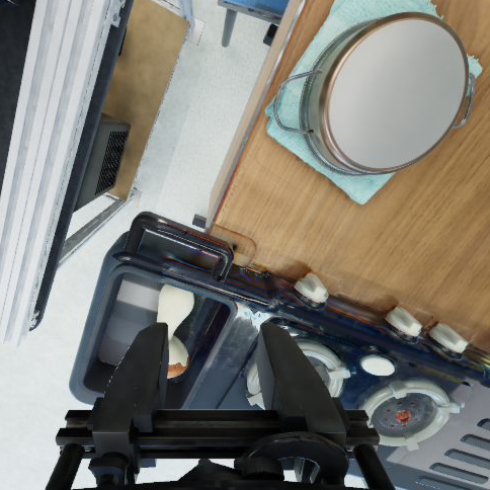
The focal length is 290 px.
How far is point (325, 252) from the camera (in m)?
0.26
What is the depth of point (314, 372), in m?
0.10
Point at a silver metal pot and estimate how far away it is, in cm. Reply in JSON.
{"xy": [350, 93], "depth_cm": 17.4}
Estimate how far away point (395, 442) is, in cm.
27.2
